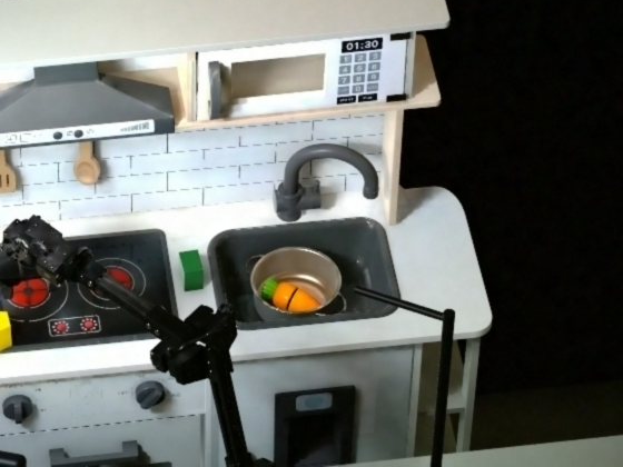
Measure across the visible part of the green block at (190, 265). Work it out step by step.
Real size ≈ 5.2 cm
Edge pixels: (188, 251), (194, 289)
Apparent size = √((194 − 188)² + (289 − 251)²) = 38 px
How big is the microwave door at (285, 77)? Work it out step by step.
Real size ≈ 26.8 cm
Edge pixels: (197, 86), (404, 66)
Apparent size = √((404 − 197)² + (86 − 66)²) = 208 px
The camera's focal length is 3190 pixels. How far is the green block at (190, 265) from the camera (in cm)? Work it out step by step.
Distance = focal length × real size / apparent size = 3190 × 5.2 / 38 = 436.5 cm
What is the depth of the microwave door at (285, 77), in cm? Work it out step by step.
Distance = focal length × real size / apparent size = 3190 × 26.8 / 208 = 411.0 cm
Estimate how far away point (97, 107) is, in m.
4.058
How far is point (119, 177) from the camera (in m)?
4.286
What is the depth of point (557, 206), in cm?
509.5
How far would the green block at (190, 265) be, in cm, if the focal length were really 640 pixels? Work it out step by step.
Distance = focal length × real size / apparent size = 640 × 5.2 / 38 = 87.6 cm
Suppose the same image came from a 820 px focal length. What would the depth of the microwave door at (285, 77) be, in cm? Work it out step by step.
Distance = focal length × real size / apparent size = 820 × 26.8 / 208 = 105.7 cm
